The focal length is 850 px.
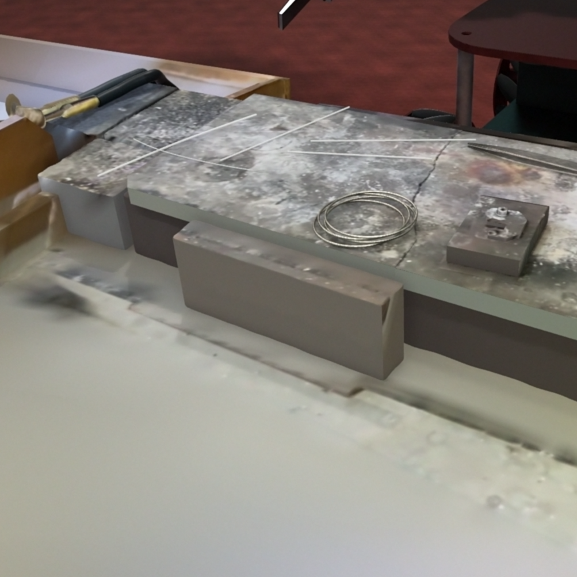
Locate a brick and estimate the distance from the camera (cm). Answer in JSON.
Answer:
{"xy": [284, 280], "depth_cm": 54.9}

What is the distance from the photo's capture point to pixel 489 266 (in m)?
0.514

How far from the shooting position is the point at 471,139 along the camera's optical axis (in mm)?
665

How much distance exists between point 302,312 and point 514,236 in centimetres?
14.1

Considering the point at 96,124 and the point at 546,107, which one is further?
the point at 546,107

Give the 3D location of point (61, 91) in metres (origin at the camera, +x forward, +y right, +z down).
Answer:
(1.361, -0.363, -0.315)

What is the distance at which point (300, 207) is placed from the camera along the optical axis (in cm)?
60.0

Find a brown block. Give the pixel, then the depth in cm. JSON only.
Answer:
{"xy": [516, 225], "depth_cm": 52.9}

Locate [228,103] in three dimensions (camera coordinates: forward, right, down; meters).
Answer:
(0.807, -0.057, -0.175)

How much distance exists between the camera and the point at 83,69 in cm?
132.5

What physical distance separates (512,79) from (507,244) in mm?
1037

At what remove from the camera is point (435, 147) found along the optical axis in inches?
26.02

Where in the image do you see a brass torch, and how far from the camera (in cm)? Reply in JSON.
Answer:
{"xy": [90, 102], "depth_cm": 81.3}

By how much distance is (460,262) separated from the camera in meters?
0.522

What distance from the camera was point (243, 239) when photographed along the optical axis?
58.6cm

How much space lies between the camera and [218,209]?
0.608m

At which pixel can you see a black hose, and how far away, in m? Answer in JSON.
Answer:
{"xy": [125, 88], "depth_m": 0.841}

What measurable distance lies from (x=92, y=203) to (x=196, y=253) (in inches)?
5.80

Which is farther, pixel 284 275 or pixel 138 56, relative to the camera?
pixel 138 56

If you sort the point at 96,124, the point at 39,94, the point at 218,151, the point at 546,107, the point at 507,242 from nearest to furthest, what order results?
the point at 507,242 → the point at 218,151 → the point at 96,124 → the point at 546,107 → the point at 39,94

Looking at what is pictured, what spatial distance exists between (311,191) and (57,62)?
88.1 cm
